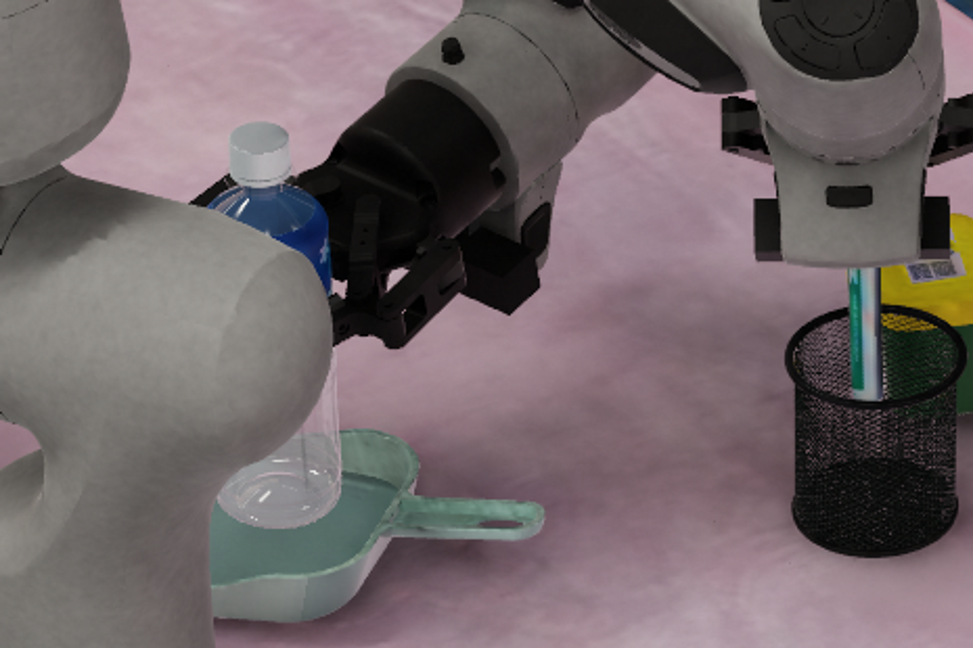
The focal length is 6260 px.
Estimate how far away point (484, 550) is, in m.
3.117
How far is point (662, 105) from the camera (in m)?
3.454
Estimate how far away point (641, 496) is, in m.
3.152
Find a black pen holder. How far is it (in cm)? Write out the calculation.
Position in the image: (902, 515)
Endpoints: (795, 430), (956, 430)
Size in pixels = 956 - 795 = 161 px
Physical size ≈ 8.0 cm
Depth = focal length × physical size / size in pixels = 6260 × 8.0 / 161 = 311.1 cm
